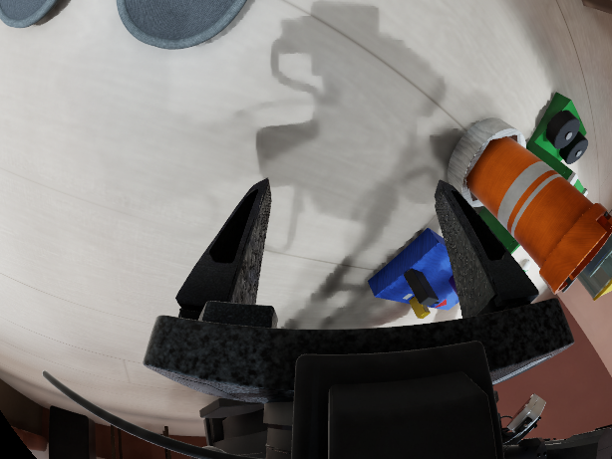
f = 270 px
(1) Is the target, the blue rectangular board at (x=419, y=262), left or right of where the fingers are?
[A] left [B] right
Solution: B
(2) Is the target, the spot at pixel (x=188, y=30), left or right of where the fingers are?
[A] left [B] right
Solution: A
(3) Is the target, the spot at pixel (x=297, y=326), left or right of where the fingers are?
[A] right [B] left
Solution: B
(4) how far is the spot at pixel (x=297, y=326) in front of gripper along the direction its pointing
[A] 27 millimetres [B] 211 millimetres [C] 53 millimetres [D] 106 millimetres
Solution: C
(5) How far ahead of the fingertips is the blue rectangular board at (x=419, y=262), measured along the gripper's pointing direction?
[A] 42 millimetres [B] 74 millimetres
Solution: B
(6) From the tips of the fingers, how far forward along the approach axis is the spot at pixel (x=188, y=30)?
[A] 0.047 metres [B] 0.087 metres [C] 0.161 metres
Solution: A
